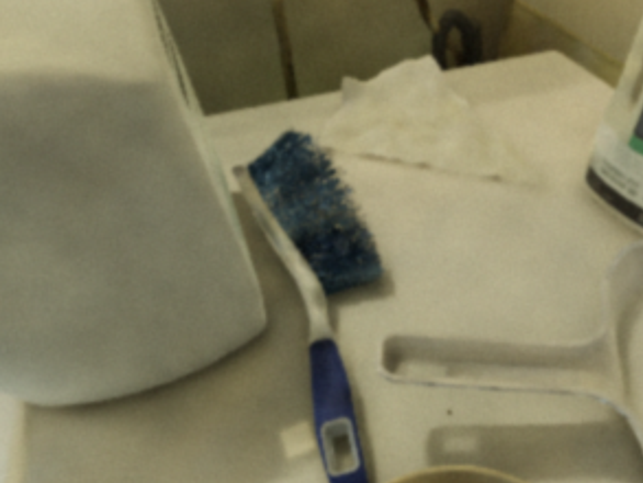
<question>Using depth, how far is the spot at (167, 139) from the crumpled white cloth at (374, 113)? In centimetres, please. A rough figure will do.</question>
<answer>Approximately 34 cm.</answer>
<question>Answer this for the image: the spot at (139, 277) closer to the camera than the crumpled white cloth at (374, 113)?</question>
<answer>Yes.</answer>
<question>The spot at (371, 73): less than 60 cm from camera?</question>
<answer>No.</answer>
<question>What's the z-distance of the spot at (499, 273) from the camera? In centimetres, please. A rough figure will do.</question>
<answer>Approximately 31 cm.</answer>
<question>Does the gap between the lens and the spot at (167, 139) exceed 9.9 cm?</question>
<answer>Yes.</answer>
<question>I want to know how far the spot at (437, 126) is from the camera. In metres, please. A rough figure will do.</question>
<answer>Approximately 0.48 m.</answer>
